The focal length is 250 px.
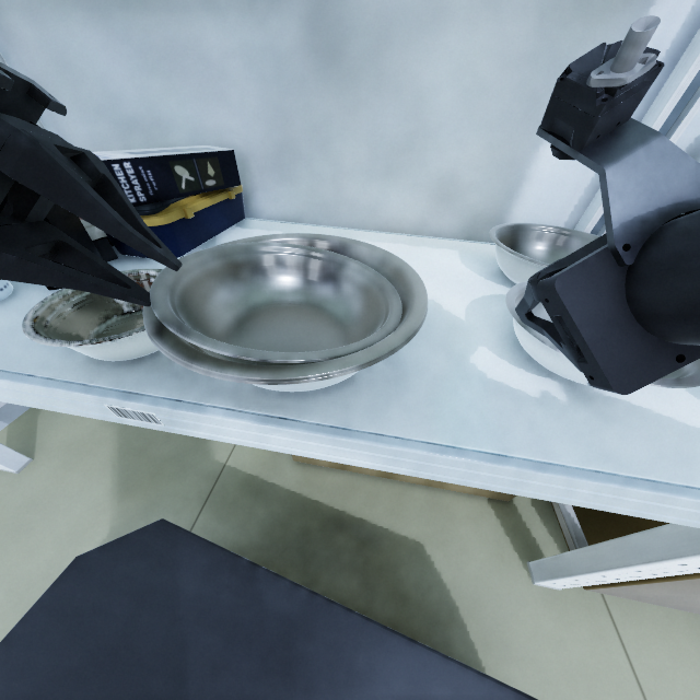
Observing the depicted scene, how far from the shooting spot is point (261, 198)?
0.574 m

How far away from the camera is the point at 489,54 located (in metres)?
0.383

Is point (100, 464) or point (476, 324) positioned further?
point (100, 464)

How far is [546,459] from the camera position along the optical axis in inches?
7.71

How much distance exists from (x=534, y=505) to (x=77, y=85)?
4.258ft

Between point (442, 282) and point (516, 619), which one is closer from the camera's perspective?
point (442, 282)

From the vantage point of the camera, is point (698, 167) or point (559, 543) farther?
point (559, 543)

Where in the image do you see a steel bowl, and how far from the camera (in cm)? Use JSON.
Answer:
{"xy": [404, 272], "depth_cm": 26.7}

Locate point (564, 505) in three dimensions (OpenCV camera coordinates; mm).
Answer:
(391, 284, 456)

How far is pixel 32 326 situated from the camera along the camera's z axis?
216mm

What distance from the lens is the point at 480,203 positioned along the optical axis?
0.514m

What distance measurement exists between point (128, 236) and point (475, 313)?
0.358 meters

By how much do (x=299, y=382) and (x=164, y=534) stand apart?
32.9 centimetres

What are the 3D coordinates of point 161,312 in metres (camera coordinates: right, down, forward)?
(-0.130, -0.026, 0.172)

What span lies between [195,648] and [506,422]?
1.220 feet

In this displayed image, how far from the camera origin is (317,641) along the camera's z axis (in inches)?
10.01

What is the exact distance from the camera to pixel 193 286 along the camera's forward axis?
23.9 centimetres

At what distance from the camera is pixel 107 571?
285 mm
